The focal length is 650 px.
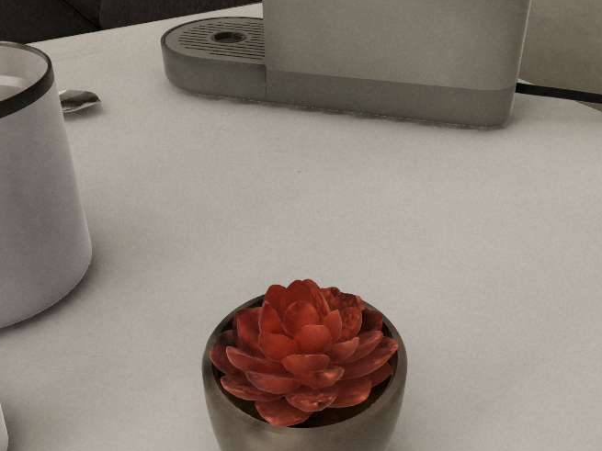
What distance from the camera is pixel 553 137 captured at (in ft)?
1.40

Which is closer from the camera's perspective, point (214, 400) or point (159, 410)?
point (214, 400)

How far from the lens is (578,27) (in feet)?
2.24

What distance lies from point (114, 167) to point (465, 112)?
23.0 cm

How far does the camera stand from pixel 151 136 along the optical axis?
43.4cm

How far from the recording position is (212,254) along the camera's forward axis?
0.32 metres

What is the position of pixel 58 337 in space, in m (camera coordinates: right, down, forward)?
(-0.102, 0.047, 0.278)

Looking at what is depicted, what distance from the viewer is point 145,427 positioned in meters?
0.24

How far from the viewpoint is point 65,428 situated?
0.24m

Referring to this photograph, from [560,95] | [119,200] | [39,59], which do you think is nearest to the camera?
[39,59]

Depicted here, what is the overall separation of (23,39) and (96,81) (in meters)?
0.97

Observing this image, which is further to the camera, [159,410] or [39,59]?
[39,59]

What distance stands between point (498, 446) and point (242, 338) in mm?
107

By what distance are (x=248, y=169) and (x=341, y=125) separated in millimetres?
85

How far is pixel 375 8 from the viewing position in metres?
0.41

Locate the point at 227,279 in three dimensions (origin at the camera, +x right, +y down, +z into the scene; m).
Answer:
(-0.035, 0.025, 0.308)

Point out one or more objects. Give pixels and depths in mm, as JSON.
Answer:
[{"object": "silver spoon", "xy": [85, 99], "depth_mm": 472}]

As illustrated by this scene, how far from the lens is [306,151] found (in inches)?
16.29
